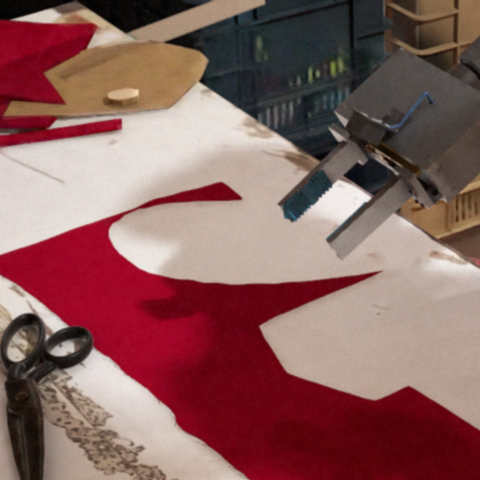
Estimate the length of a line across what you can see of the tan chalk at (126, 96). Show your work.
True size ~ 3.4 cm
Endpoints: (107, 96), (138, 96)
Size in the image = 138 - 107 = 31 px
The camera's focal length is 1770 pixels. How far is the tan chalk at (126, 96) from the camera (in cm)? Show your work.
Distance from the camera = focal length * true size / size in the image = 1770 * 3.4 / 31 = 194.1 cm
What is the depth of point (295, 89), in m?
3.06
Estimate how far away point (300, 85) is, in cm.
305.1
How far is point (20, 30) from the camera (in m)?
2.16
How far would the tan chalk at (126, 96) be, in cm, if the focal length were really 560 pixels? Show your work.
Distance from the camera = focal length * true size / size in the image = 560 * 3.4 / 31 = 61.4 cm
